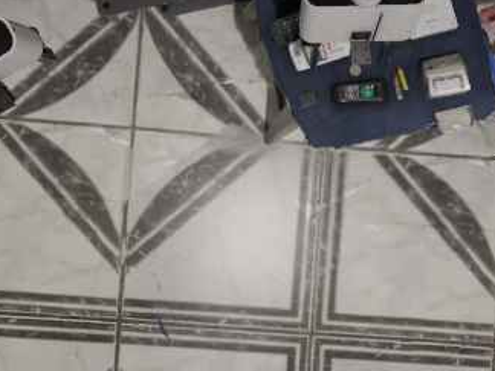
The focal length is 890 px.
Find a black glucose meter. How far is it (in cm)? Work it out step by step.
Location: (376, 90)
Opposite edges: (330, 92), (388, 92)
Size in the image = 388 - 330 = 58 px
Physical size ~ 9.7 cm
Distance from the camera = focal length * physical size / size in the image = 890 * 9.7 / 58 = 148.8 cm
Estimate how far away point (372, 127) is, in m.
1.51
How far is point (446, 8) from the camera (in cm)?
150.6
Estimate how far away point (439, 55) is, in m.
1.52
